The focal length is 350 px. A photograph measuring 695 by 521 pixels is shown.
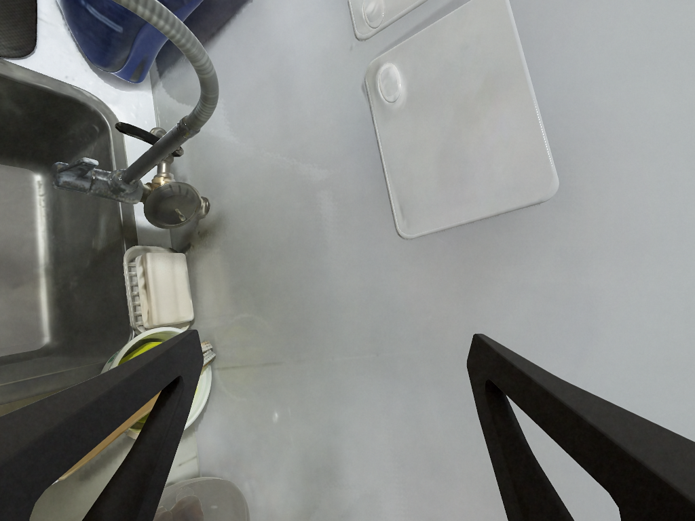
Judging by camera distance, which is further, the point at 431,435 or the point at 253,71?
the point at 253,71

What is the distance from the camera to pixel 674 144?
223 mm

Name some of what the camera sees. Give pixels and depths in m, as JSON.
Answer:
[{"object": "white square plate", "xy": [494, 141], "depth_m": 0.279}, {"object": "flexible neck tap spout", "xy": [208, 103], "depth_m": 0.280}, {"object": "grey metal tap fitting", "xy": [73, 180], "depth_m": 0.350}, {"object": "black faucet handle", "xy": [145, 134], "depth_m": 0.402}]

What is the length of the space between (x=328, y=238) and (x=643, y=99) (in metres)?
0.272

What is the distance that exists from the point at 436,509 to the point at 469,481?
0.143ft

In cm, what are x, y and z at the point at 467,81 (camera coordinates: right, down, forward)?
(10.0, -15.0, 29.0)

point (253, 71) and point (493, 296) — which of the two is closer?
point (493, 296)

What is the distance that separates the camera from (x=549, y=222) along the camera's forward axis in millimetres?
260

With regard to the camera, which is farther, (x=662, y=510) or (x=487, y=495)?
(x=487, y=495)

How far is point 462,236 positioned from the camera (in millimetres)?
295

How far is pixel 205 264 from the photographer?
483 mm

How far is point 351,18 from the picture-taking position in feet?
1.167

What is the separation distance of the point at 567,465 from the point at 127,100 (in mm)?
684

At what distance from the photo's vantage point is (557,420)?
7.2 cm

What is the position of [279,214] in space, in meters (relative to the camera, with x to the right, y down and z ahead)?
(-0.080, -0.054, 0.408)

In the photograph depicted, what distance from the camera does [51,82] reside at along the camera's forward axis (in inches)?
17.39

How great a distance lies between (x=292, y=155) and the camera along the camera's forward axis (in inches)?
15.68

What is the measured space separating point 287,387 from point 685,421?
340mm
